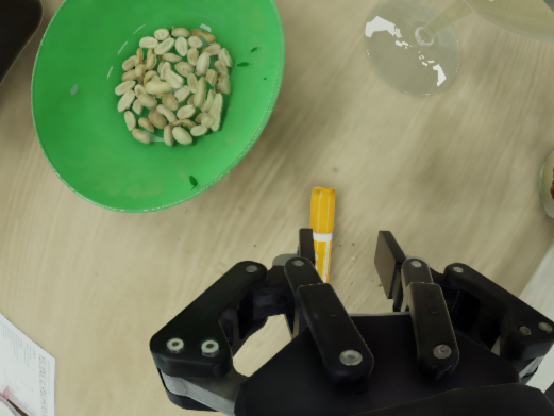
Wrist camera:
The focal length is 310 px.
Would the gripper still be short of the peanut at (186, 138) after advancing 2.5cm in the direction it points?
yes
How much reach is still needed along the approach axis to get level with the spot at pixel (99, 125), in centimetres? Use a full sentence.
The approach-axis offset between the TCP and the spot at pixel (99, 125) is 3.5cm.
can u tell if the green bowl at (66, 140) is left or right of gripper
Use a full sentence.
Relative to my fingers, the green bowl at (66, 140) is on my left.
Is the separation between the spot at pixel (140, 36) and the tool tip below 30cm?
yes
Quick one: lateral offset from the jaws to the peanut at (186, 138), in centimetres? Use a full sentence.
Taken left-right from the claw, the peanut at (186, 138) is located 9.8cm to the left.
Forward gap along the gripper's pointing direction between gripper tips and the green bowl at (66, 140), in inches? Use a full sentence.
Ignoring sideways offset, the green bowl at (66, 140) is ahead of the fingertips along the gripper's pointing direction by 0.2in.
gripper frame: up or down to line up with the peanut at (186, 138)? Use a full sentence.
To aim directly at the peanut at (186, 138), the end effector must shift, in its own frame, up.
